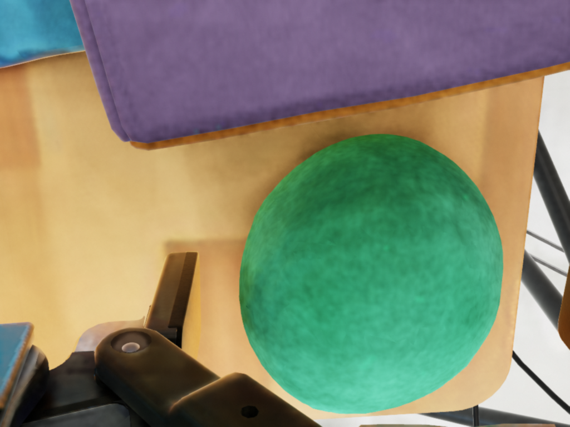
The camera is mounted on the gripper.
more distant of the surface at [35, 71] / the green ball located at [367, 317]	the surface at [35, 71]
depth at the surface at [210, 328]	8.0 inches
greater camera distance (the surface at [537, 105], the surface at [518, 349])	the surface at [518, 349]
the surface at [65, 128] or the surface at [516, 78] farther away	the surface at [65, 128]
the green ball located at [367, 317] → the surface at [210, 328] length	3.2 inches
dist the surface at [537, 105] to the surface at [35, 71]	5.3 inches
